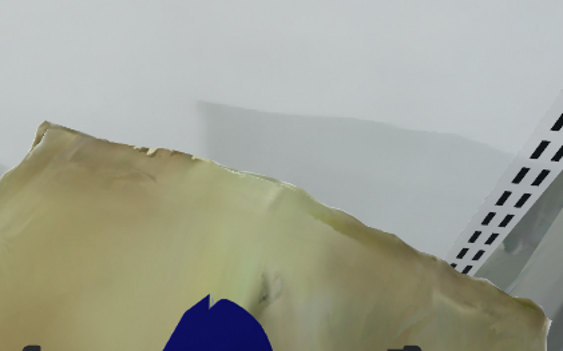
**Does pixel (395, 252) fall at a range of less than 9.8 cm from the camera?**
Nope.

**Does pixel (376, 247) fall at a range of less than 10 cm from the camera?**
Nope.

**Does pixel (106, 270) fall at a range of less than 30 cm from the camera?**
Yep.

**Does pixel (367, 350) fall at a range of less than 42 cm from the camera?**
Yep.

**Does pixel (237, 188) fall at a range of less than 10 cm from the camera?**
Nope.

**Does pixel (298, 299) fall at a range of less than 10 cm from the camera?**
Nope.

